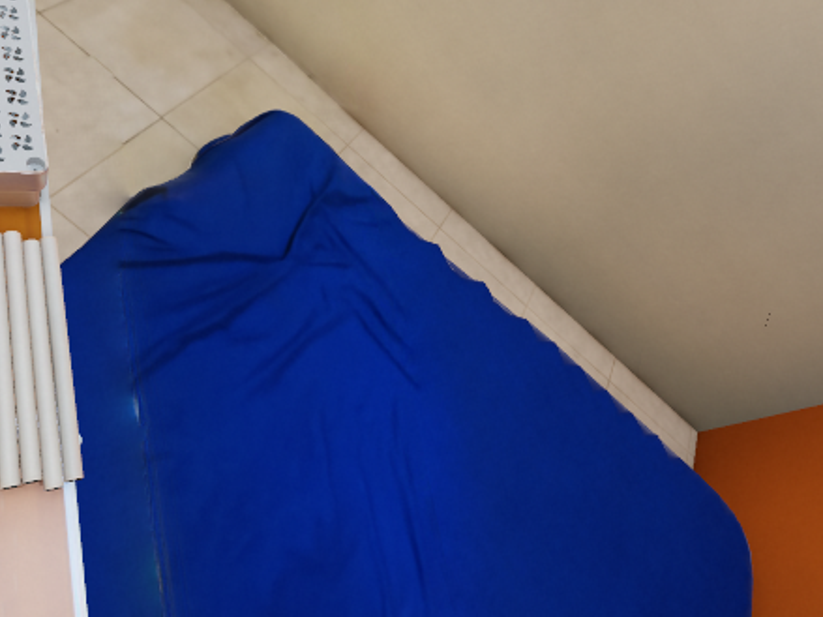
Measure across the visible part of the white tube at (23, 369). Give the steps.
Real span: about 25.0 cm
Edges: (12, 230), (32, 483)
Span in pixels = sqrt((32 - 12)^2 + (483 - 230)^2) = 254 px
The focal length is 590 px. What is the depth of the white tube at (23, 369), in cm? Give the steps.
Depth = focal length * real span / span in pixels = 590 * 25.0 / 254 = 58.1 cm
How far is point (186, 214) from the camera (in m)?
1.18
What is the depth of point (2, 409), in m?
0.53
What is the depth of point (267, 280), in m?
1.22
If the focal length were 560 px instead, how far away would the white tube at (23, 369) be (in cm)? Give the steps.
Depth = focal length * real span / span in pixels = 560 * 25.0 / 254 = 55.1 cm
